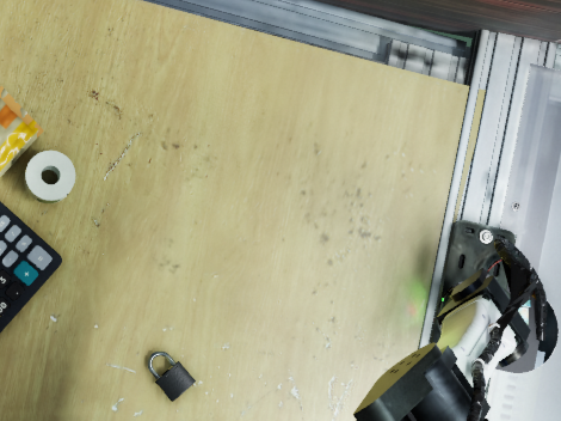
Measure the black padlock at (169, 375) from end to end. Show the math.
Physical size ≈ 5.2 cm
Edges: (152, 354), (184, 392)
Apparent size = √((184 − 152)² + (392 − 354)²) = 50 px
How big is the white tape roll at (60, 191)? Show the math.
Physical size ≈ 5.4 cm
Edges: (49, 150), (49, 203)
Apparent size = 203 − 150 = 53 px
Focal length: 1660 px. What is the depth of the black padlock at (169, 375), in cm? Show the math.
Distance from the camera = focal length × physical size / apparent size = 1660 × 5.2 / 50 = 172.6 cm
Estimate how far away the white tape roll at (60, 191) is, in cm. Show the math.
Distance from the camera = focal length × physical size / apparent size = 1660 × 5.4 / 53 = 169.1 cm
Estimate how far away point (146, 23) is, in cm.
178.8
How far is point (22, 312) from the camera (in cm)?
172.9
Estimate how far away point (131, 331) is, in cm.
174.4
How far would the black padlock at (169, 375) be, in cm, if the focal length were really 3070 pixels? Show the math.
Distance from the camera = focal length × physical size / apparent size = 3070 × 5.2 / 50 = 319.3 cm
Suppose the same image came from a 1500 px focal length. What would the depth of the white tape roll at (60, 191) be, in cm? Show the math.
Distance from the camera = focal length × physical size / apparent size = 1500 × 5.4 / 53 = 152.8 cm
